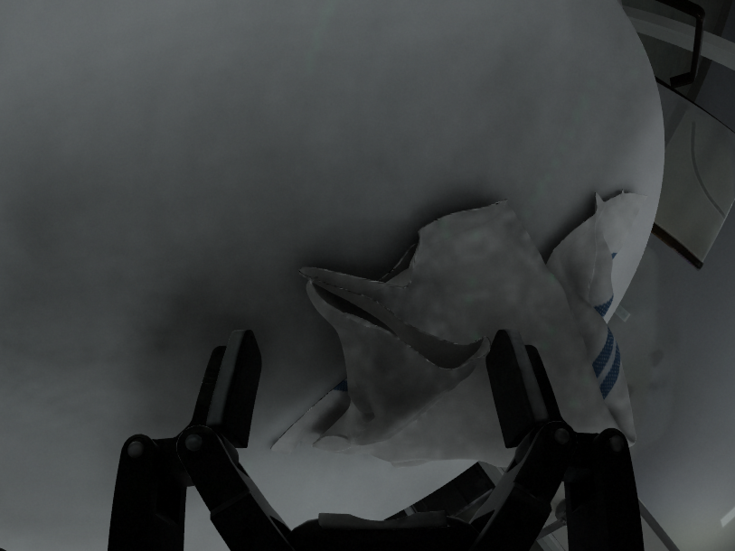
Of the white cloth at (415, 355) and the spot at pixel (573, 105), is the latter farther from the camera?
yes
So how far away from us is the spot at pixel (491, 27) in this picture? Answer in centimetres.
about 10.3 centimetres
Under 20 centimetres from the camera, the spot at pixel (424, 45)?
yes
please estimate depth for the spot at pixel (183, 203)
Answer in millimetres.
about 95 millimetres
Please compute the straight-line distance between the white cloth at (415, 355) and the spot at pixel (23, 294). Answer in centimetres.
about 12.7 centimetres
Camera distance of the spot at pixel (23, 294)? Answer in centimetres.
about 8.0 centimetres
